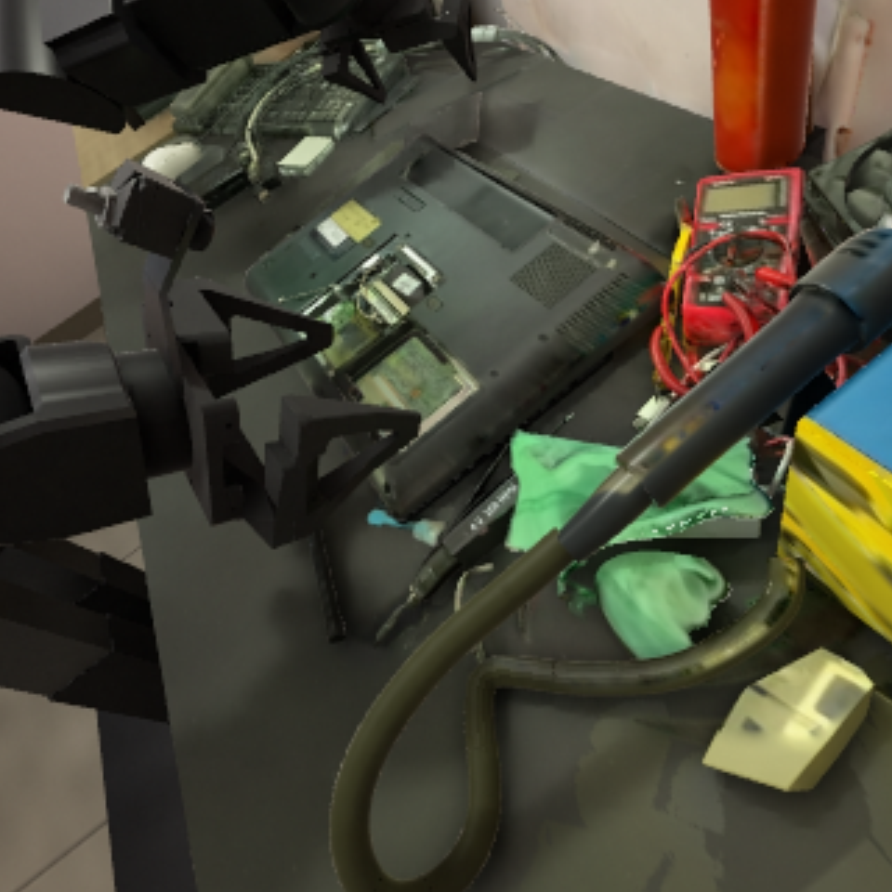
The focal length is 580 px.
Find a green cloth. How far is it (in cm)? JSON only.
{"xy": [650, 583], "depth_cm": 29.8}
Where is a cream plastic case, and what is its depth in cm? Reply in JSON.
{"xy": [773, 728], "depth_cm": 25.0}
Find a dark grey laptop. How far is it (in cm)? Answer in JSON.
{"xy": [472, 349], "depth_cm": 41.0}
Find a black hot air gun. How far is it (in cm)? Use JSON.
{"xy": [879, 263], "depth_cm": 22.2}
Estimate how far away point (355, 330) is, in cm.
49.3
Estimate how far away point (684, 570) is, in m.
0.293
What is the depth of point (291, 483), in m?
0.237
